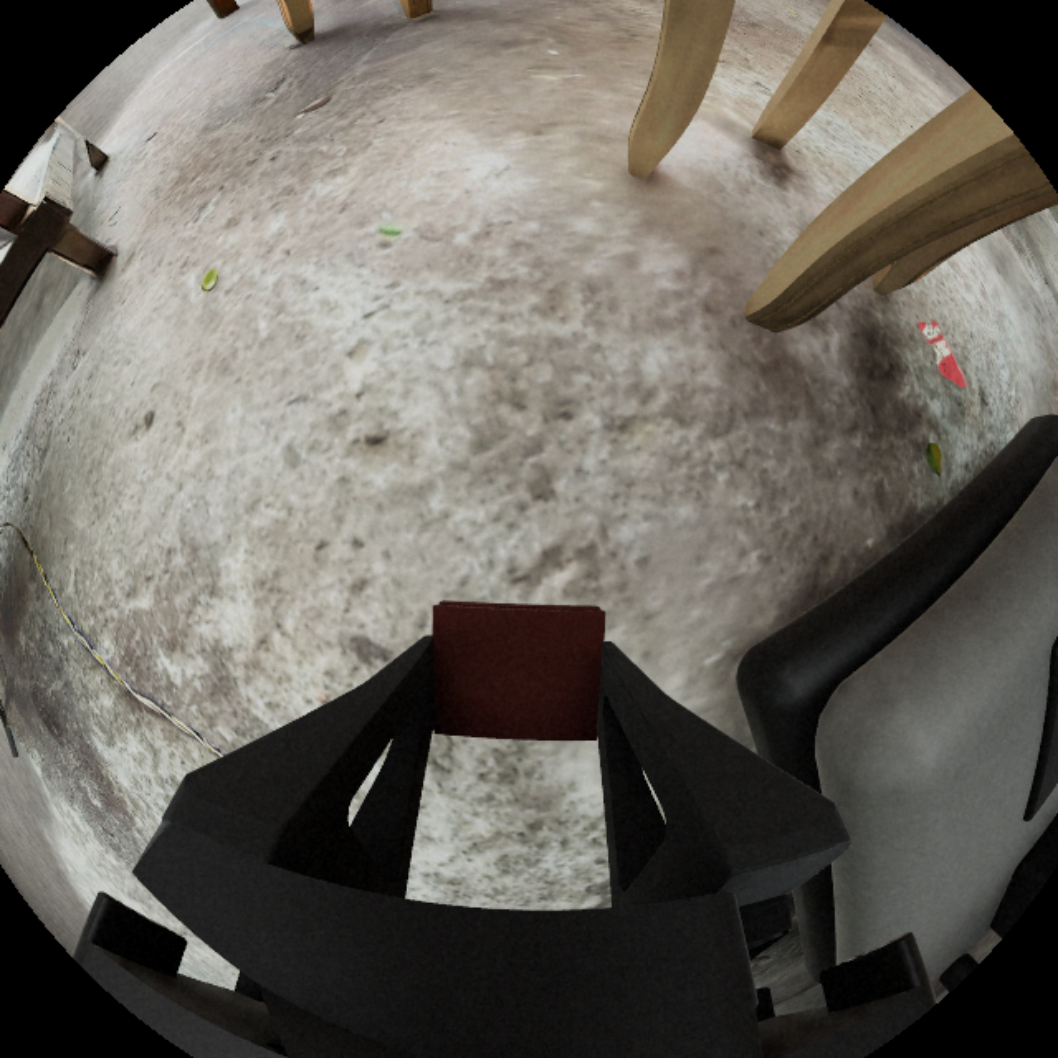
Can you estimate how wide the dark red square block actually is? (in centimeters) Round it. Just the number.
4

Now determine: the dark red square block or the red white scrap, which is farther from the camera?
red white scrap

What's the depth of the light wooden round top stool near (x=842, y=242) in this frame? (in centimeters) Round it. Just the number.
15

